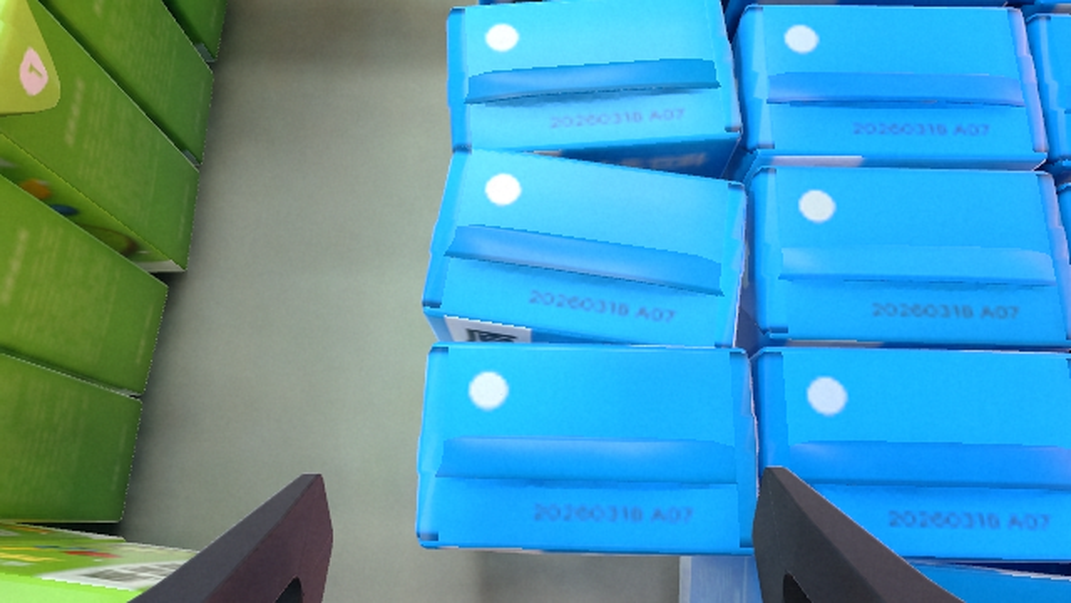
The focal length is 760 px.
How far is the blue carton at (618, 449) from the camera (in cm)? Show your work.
Actual size ≈ 6.4 cm
Opposite edges: (418, 445), (757, 453)
Size in pixels = √((757 - 418)² + (453 - 445)²) = 339 px
Depth = focal length × actual size / size in pixels = 760 × 6.4 / 339 = 14.3 cm
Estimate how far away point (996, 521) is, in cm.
14.0
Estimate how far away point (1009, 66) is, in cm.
17.0
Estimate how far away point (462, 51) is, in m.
0.172
